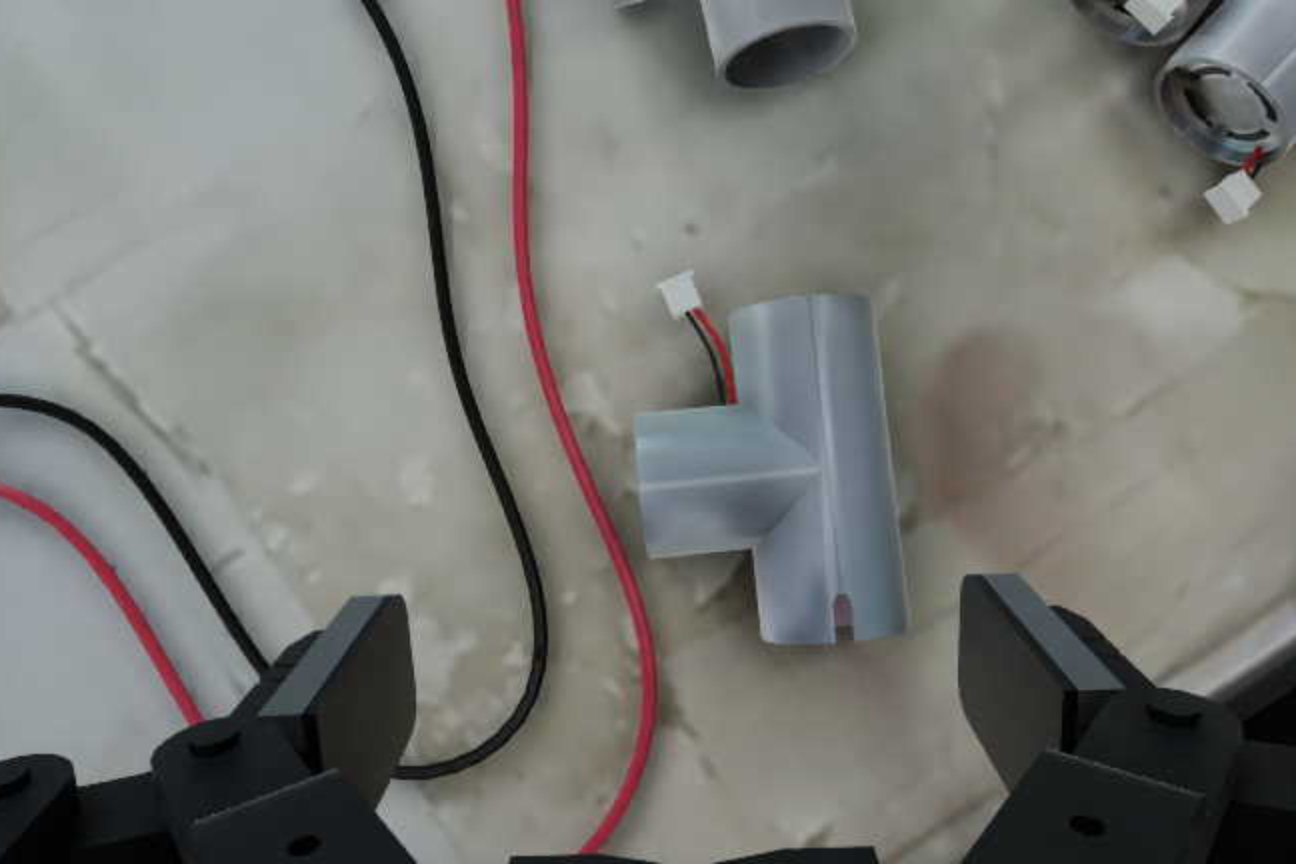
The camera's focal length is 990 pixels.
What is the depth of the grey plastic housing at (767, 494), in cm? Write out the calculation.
Actual size ~ 7.3 cm
Endpoints: (746, 306), (784, 643)
Size in pixels = sqrt((784 - 746)**2 + (643 - 306)**2) = 339 px
Distance from the camera = focal length * actual size / size in pixels = 990 * 7.3 / 339 = 21.3 cm
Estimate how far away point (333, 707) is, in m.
0.114
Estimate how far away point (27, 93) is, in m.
0.255
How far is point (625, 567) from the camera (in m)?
0.235
